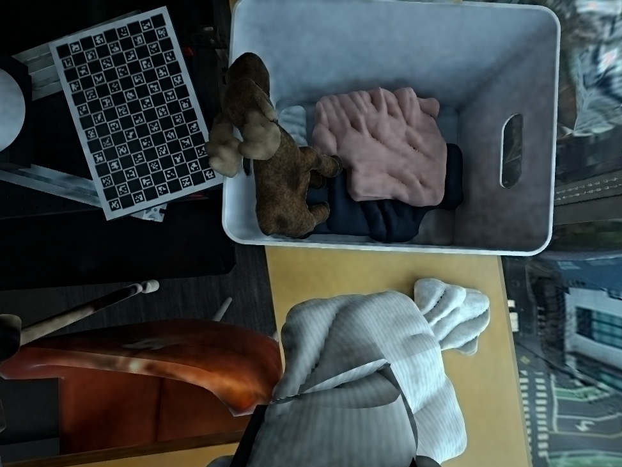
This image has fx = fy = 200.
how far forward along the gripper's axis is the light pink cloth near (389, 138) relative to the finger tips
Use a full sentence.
In the gripper's forward direction, the gap from the tips to the light pink cloth near (389, 138) measures 18.6 cm.
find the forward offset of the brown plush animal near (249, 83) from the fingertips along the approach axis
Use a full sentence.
The forward offset of the brown plush animal from the gripper's fingertips along the approach axis is 5.9 cm.
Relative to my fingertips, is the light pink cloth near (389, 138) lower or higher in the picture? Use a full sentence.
In the picture, the light pink cloth near (389, 138) appears higher than the fingertips.
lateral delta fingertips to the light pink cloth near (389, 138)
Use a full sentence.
To be in line with the light pink cloth near (389, 138), the fingertips should slide 10.1 cm to the right.
